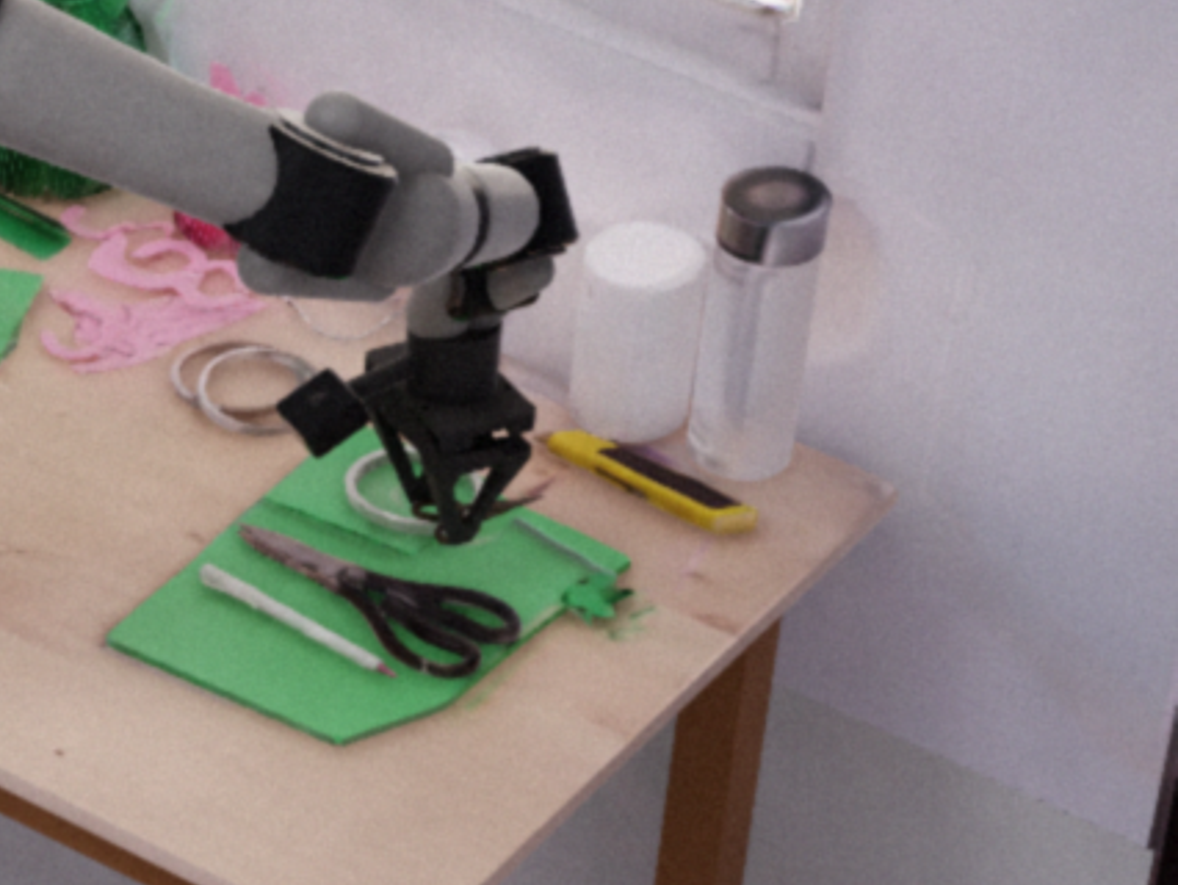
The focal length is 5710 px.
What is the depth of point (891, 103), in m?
3.526
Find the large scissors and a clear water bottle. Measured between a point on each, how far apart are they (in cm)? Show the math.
Large scissors: at (399, 593), depth ≈ 347.1 cm
Clear water bottle: at (753, 360), depth ≈ 356.9 cm
Difference in the image plane ≈ 26.7 cm
Depth difference = 356.9 - 347.1 = 9.8 cm
Total distance = sqrt(difference in the image plane^2 + depth difference^2) = sqrt(26.7^2 + 9.8^2) = 28.4 cm
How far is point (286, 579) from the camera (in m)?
3.494
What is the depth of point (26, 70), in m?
2.971
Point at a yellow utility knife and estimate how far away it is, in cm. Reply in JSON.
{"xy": [637, 482], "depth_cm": 359.4}
